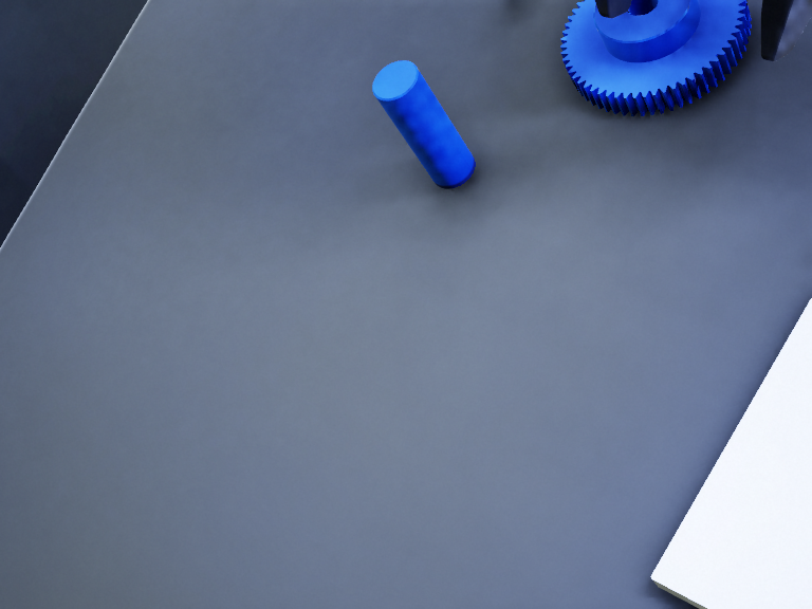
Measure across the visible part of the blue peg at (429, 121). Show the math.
True size ≈ 1.6 cm
Edge pixels: (404, 138), (445, 111)
Size in pixels = √((445 − 404)² + (138 − 111)²) = 49 px
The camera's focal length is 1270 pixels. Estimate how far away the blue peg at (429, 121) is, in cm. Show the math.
Distance = focal length × true size / size in pixels = 1270 × 1.6 / 49 = 41.5 cm
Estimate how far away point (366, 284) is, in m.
0.431
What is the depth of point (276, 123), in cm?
49.2
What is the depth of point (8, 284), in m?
0.508
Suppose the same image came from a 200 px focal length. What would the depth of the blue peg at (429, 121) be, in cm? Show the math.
Distance = focal length × true size / size in pixels = 200 × 1.6 / 49 = 6.5 cm
